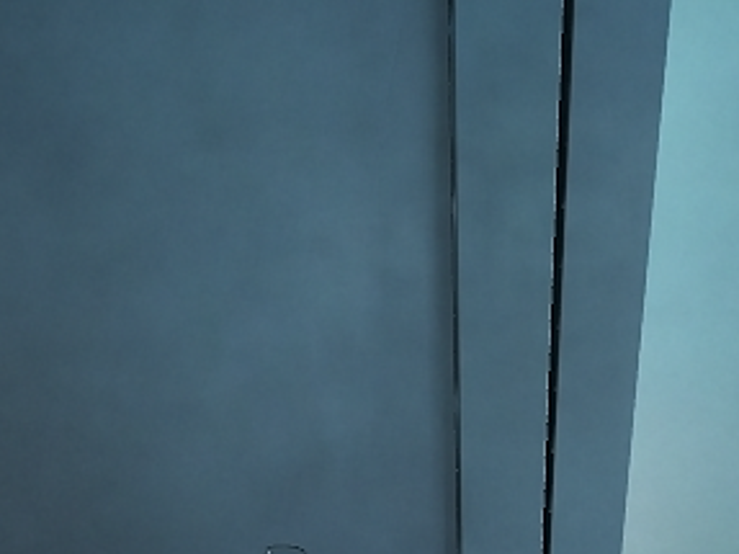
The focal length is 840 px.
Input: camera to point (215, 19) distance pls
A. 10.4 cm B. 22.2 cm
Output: B
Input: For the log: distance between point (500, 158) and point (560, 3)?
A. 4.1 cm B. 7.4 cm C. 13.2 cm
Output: A
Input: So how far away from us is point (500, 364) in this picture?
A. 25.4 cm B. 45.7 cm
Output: A
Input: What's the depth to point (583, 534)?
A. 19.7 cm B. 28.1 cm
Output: B
